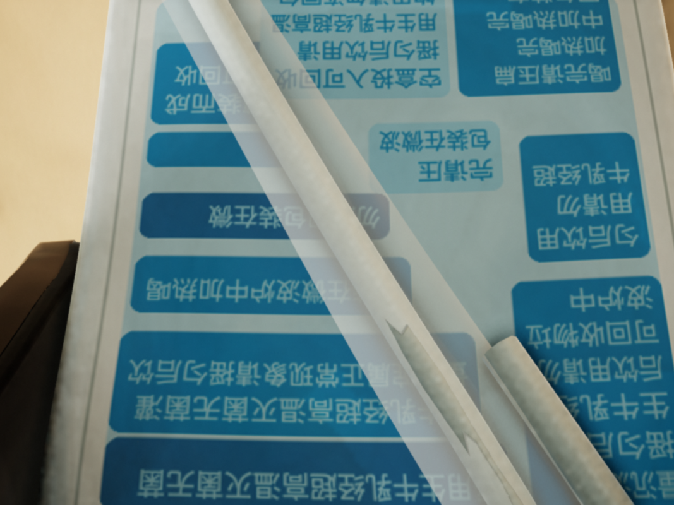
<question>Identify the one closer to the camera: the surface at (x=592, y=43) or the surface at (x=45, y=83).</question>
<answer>the surface at (x=592, y=43)</answer>
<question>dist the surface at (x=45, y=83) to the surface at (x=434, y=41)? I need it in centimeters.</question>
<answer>14.6 cm</answer>
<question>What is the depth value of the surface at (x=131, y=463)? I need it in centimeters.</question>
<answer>8.8 cm</answer>
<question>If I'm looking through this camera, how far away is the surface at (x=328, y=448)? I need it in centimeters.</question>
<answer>8.9 cm</answer>
